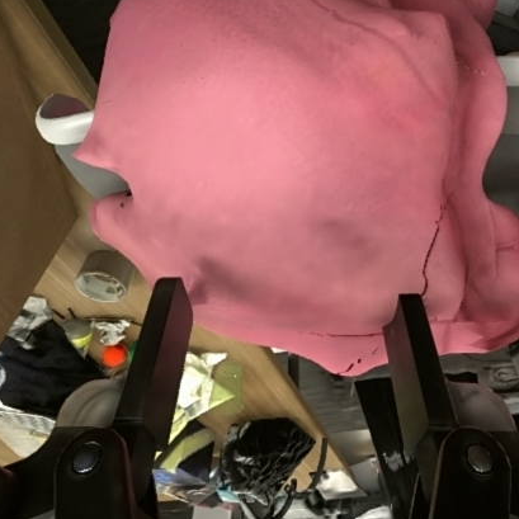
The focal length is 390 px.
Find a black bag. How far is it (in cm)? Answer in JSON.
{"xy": [264, 462], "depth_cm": 103.2}
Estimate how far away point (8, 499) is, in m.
0.068
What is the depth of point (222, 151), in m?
0.104
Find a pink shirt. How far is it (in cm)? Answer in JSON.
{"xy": [350, 194], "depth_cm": 9.8}
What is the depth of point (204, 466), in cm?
113.3
